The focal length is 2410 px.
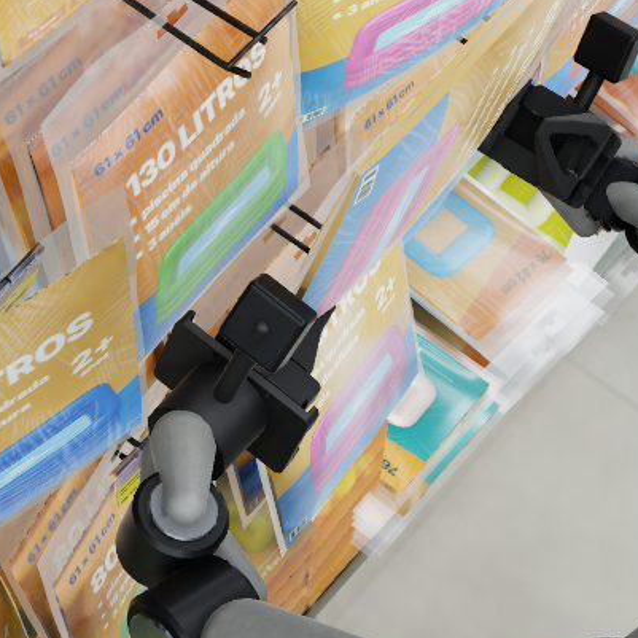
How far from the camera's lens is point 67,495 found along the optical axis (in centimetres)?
206.7

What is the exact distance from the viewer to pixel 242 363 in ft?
4.597

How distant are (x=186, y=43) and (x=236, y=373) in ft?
1.216

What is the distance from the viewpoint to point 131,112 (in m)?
1.706

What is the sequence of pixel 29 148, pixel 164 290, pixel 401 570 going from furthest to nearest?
pixel 401 570 → pixel 164 290 → pixel 29 148

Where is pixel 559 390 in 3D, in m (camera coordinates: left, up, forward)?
(-0.291, -0.087, 2.924)

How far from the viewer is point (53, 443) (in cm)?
178.1

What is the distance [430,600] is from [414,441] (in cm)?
27.8

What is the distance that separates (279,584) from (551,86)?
61.2cm

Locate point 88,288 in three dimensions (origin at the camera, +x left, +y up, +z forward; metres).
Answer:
(0.158, 0.021, 1.654)

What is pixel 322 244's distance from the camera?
137.7 centimetres

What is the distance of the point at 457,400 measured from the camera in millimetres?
2604

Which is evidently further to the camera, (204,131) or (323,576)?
(323,576)

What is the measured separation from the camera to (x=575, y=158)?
1.823 metres

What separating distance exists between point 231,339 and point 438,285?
1.282 m

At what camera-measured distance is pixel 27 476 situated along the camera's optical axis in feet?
5.885

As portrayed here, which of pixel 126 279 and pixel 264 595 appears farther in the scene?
pixel 126 279
